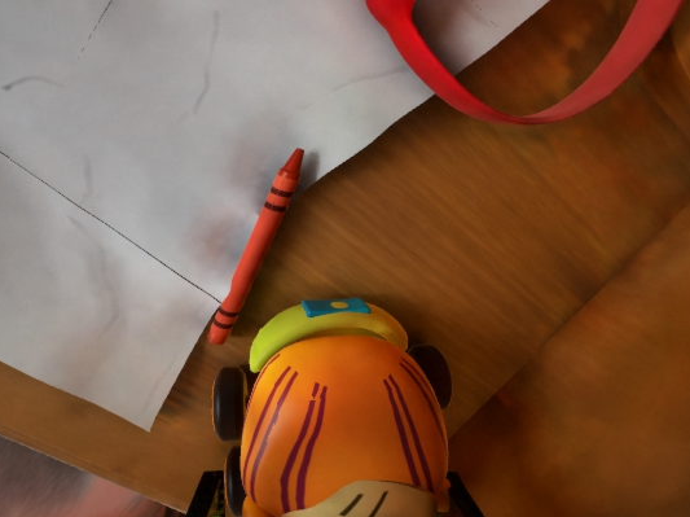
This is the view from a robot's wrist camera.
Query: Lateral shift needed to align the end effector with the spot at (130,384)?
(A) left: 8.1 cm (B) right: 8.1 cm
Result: (A) left: 8.1 cm
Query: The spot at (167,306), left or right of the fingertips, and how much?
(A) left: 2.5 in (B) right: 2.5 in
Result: (A) left: 2.5 in
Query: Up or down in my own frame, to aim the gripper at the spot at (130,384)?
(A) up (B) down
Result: (A) up
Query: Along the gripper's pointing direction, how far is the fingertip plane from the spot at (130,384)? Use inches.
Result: 0.3 in.
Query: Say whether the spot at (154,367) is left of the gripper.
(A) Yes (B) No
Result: (A) Yes
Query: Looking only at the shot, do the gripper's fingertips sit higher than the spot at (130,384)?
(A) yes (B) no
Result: (B) no
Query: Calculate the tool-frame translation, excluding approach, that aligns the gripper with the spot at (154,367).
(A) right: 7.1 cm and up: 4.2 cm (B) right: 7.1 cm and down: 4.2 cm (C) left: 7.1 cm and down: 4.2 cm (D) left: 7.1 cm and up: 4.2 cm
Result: (D) left: 7.1 cm and up: 4.2 cm
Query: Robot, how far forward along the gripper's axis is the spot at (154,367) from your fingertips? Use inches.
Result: 0.3 in.
